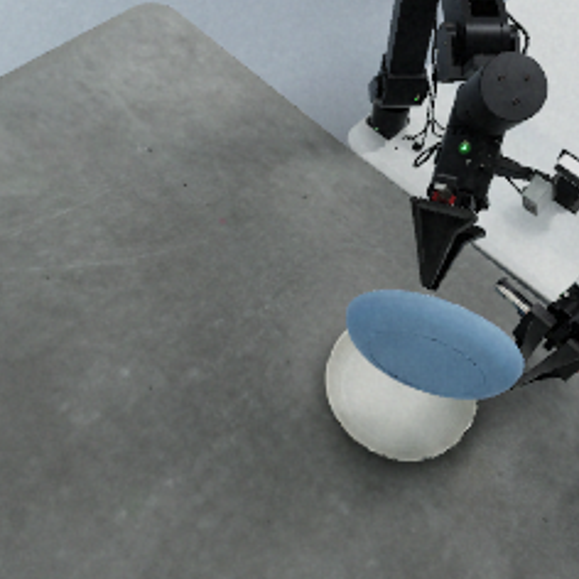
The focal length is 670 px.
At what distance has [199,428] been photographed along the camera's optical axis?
0.853 metres

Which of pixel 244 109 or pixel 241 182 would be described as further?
pixel 244 109

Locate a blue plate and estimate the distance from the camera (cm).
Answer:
[418, 347], 68.0 cm

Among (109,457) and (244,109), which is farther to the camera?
(244,109)

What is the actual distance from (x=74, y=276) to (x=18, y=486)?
282 millimetres

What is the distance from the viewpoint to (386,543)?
2.624 ft

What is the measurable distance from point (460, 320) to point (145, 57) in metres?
0.787

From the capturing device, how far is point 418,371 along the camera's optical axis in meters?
0.729

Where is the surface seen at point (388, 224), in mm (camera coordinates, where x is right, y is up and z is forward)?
(152, 101, 1010)

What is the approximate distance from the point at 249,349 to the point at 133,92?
501 millimetres

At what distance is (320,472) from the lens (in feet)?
2.737

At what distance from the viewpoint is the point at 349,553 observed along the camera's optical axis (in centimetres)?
79.3

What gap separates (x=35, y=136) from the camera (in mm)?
1053

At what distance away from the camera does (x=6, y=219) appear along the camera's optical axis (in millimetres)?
979

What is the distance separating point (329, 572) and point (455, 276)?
439 millimetres

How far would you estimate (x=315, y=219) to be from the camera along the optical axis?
3.304 ft

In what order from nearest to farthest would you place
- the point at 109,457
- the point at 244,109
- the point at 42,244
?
the point at 109,457 < the point at 42,244 < the point at 244,109

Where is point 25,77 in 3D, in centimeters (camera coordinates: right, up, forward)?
(-43.7, 35.5, 110.9)
